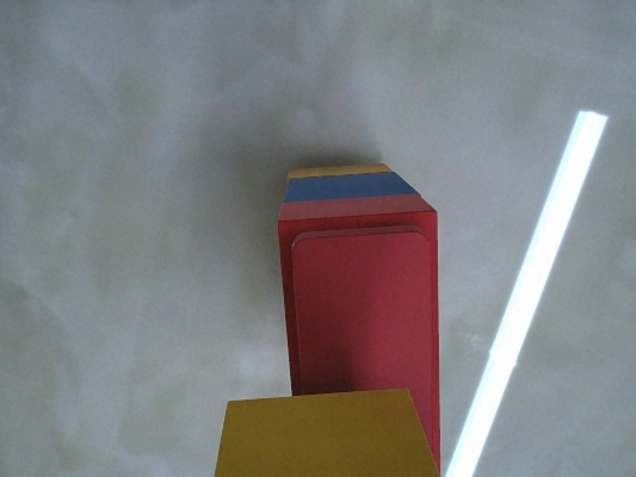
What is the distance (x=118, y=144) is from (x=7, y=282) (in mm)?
62

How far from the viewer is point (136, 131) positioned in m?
0.18

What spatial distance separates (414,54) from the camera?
0.18 m

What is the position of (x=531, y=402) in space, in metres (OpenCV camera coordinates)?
(0.078, 0.060, 0.211)

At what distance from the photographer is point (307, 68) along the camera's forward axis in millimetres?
180

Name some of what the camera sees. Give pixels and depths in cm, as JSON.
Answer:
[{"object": "blue toy brick", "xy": [381, 181], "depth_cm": 15.2}]

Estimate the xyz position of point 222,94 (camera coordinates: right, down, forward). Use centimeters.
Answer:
(-3.0, -4.6, 18.1)

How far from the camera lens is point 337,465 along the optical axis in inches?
3.23

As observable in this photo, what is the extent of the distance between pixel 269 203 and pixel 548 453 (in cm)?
14.1

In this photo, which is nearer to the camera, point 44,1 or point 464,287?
point 44,1

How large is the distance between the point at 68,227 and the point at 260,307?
70 millimetres

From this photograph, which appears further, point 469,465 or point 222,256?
point 469,465

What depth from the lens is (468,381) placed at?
0.683ft

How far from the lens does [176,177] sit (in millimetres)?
188

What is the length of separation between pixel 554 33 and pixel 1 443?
0.24 meters

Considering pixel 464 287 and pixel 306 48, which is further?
pixel 464 287

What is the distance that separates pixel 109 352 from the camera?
20.2 centimetres

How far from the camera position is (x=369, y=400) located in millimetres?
97
